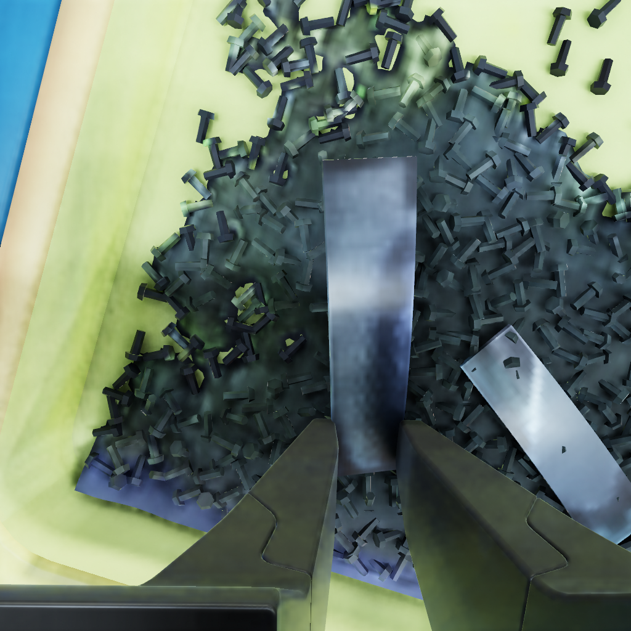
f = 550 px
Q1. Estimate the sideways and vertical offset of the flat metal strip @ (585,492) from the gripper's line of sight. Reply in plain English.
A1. I'd say 51 mm to the right and 17 mm down.

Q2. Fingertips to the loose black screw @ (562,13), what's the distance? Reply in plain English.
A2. 97 mm, roughly.

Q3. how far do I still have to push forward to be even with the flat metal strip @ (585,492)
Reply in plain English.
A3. About 7 mm.

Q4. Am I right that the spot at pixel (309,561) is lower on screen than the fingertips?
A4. Yes.

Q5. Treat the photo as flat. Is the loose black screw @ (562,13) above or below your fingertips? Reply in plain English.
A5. The loose black screw @ (562,13) appears above the fingertips in the photo.

